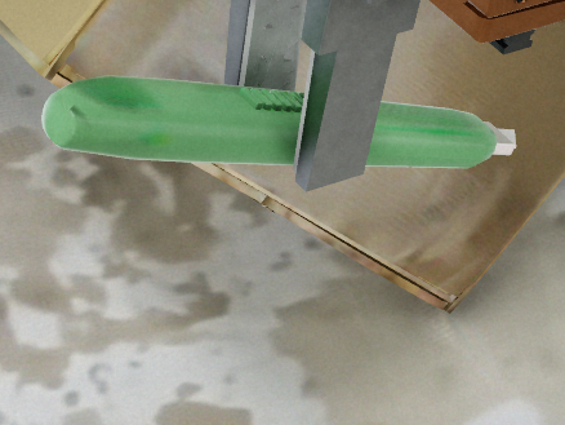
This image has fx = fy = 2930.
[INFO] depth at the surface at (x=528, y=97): 96.5 centimeters
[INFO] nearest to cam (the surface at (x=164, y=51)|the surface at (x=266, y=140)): The surface at (x=266, y=140)
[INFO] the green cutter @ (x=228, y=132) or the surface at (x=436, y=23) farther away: The surface at (x=436, y=23)
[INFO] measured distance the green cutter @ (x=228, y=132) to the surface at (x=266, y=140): 1.2 centimeters
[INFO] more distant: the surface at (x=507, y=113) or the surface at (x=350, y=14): The surface at (x=507, y=113)
